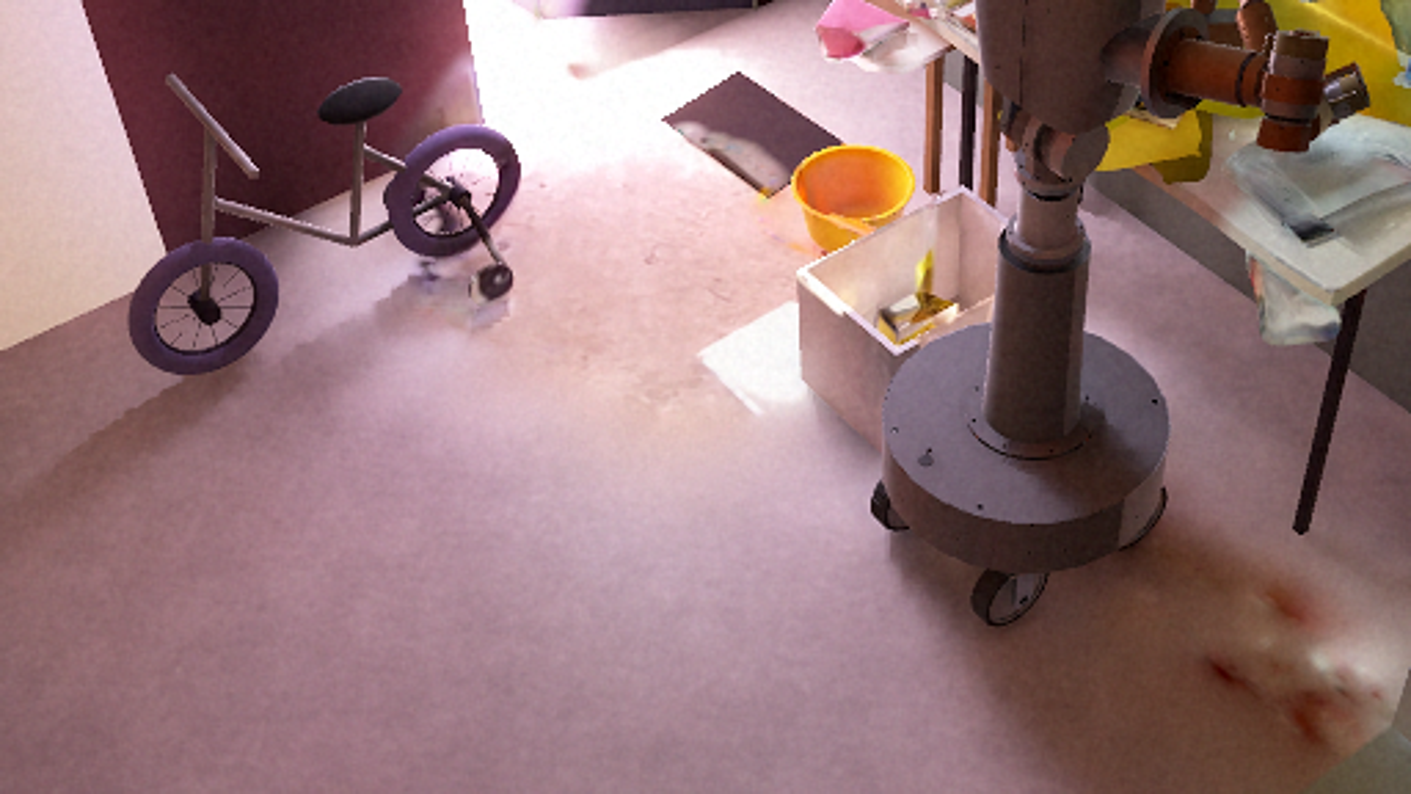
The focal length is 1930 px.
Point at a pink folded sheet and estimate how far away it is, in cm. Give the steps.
Position in the image: (850, 23)
Endpoints: (815, 30), (906, 30)
Size in the image = 906 - 815 = 91 px
Actual size ≈ 19.2 cm
Depth = focal length · actual size / size in the image = 1930 · 19.2 / 91 = 407.2 cm
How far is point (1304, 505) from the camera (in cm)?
380.1
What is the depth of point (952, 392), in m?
3.734
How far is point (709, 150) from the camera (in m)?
4.852
